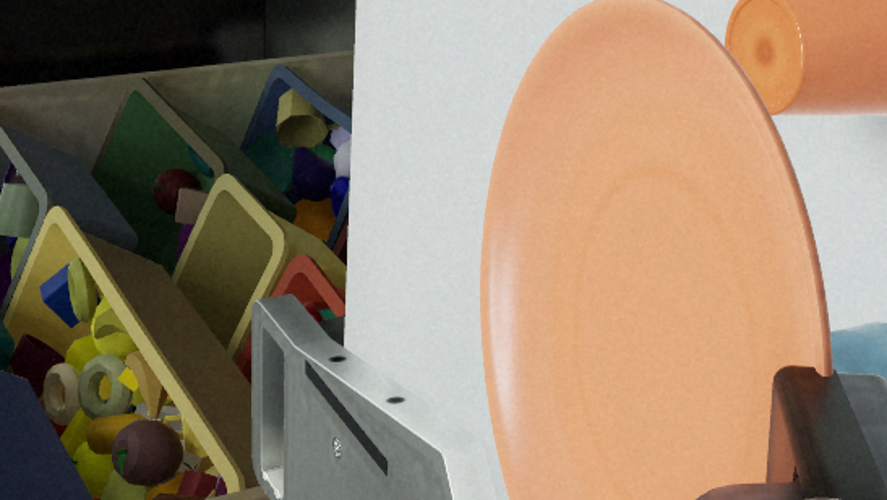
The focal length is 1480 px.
[request] In the approach direction, what's the distance between the fingertips and the orange toy tumbler? Answer in inches. A rough figure will do. Number only.
[reply] 8
[request] If you want to line up with the orange toy tumbler, is it a left or a right move?
[reply] right
